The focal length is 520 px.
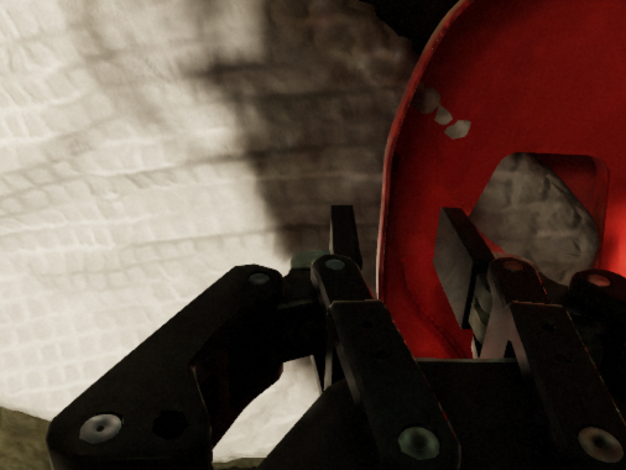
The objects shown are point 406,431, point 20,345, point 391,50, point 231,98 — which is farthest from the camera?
point 20,345

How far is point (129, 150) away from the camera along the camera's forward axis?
0.228 m

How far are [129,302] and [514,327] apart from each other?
0.769 ft

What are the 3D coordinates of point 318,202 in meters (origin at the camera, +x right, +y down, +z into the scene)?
(0.003, -0.015, 0.233)

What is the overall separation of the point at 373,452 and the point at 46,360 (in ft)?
0.923

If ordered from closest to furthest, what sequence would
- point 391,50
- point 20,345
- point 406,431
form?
point 406,431 < point 391,50 < point 20,345

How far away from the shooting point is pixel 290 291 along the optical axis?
0.404ft

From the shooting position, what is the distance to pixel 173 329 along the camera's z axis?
0.100m

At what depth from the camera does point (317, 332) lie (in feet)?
0.406

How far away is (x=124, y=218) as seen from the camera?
0.254 meters

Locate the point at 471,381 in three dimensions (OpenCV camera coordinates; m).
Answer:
(0.028, 0.026, 0.093)

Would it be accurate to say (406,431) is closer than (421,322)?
Yes

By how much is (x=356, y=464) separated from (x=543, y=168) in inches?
6.26

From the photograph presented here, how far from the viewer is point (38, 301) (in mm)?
294

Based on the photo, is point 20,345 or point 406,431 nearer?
point 406,431

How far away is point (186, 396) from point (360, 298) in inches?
1.62

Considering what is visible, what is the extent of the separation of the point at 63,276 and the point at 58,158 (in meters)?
0.076

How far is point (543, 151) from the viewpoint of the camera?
190mm

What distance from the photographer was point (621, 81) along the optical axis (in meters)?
0.179

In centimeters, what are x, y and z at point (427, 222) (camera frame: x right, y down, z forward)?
(4.5, -0.5, 20.3)

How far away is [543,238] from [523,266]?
9.2 centimetres

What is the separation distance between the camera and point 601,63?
177 millimetres
